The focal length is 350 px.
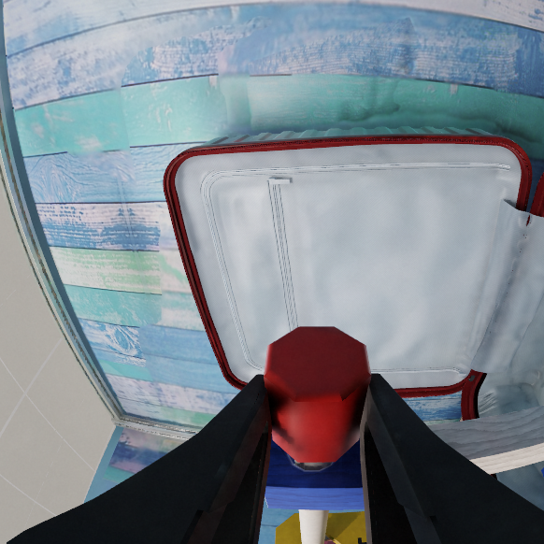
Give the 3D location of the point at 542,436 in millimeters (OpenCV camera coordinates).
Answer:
(98, 67, 96)

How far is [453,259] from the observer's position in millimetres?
399

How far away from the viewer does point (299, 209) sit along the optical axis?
1.315 feet

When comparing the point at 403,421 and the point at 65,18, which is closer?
the point at 403,421

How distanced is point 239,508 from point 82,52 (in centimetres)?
57.8

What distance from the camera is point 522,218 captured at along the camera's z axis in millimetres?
309

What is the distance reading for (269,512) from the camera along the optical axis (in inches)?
28.21

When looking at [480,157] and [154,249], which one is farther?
[154,249]

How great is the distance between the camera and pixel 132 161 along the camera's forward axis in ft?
1.662

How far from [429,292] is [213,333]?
0.316 metres

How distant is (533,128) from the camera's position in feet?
1.223

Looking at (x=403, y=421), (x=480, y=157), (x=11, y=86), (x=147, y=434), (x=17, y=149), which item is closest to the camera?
(x=403, y=421)

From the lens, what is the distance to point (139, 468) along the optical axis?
0.815 meters

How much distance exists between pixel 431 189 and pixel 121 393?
909mm

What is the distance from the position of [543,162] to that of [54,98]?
78.0cm

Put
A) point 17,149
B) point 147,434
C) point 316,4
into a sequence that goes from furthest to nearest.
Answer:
1. point 147,434
2. point 17,149
3. point 316,4

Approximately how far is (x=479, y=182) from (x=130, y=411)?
1015 millimetres

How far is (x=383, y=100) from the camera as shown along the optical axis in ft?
1.316

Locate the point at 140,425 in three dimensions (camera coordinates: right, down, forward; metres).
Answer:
(-0.374, 0.437, 0.895)

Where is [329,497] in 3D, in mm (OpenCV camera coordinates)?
(17, 77, 102)

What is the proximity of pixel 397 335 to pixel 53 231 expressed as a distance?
2.131ft

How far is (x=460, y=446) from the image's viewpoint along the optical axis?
104 millimetres

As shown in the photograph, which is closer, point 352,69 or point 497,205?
point 497,205
